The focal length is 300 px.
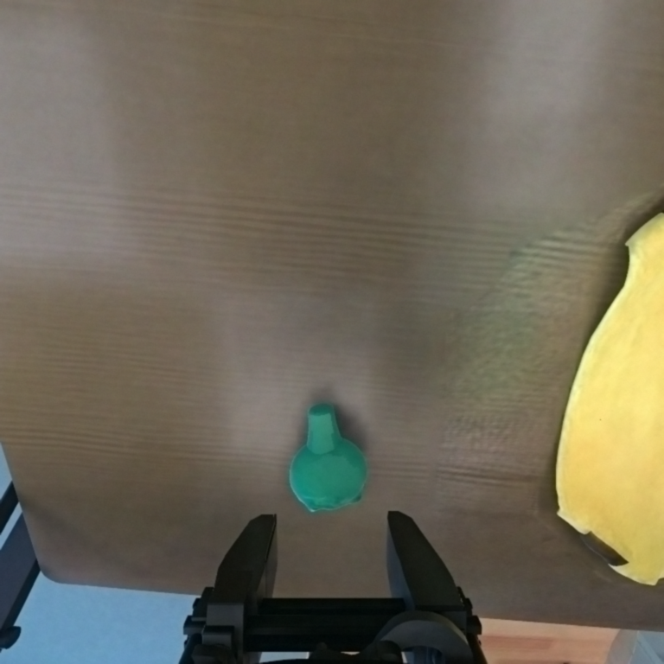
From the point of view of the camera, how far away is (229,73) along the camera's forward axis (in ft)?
0.43

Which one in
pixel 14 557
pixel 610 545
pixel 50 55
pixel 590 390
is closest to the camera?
pixel 50 55

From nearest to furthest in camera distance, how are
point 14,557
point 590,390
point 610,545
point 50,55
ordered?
point 50,55 → point 590,390 → point 610,545 → point 14,557

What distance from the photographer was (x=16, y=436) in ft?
0.64

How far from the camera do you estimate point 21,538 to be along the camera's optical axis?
24.0cm

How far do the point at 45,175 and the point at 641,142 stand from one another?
0.28 m

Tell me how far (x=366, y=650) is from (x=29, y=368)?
8.73 inches

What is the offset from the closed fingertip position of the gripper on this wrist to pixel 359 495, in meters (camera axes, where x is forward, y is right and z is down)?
(0.030, 0.015, -0.002)

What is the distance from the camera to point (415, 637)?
9.1 cm

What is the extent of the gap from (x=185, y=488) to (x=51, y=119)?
217 mm

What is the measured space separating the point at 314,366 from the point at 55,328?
147 mm

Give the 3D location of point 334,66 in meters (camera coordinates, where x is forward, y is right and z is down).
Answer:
(0.131, 0.001, -0.114)

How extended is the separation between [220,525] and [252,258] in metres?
0.19

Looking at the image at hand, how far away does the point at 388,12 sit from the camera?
125mm

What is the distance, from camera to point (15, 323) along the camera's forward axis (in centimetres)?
17.1

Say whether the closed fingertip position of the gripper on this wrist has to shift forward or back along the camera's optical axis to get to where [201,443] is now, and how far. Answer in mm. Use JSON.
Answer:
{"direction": "forward", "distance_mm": 48}

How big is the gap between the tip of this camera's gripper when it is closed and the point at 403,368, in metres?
0.09

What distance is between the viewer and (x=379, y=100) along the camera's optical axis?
13.4cm

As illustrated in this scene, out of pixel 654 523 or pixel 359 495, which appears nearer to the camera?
pixel 359 495

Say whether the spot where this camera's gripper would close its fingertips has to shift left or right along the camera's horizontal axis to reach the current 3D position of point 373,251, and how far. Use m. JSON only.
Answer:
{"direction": "right", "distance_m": 0.020}

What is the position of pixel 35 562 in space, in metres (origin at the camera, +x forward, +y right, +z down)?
(0.234, -0.227, 0.177)

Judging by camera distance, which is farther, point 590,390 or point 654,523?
point 654,523

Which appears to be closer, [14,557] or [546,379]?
[546,379]

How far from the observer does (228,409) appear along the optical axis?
0.613 ft

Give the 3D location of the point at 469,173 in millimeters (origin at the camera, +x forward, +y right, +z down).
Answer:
(143, 65, -75)

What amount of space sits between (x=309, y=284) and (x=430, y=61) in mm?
109

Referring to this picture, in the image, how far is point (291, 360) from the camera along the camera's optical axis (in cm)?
17.6
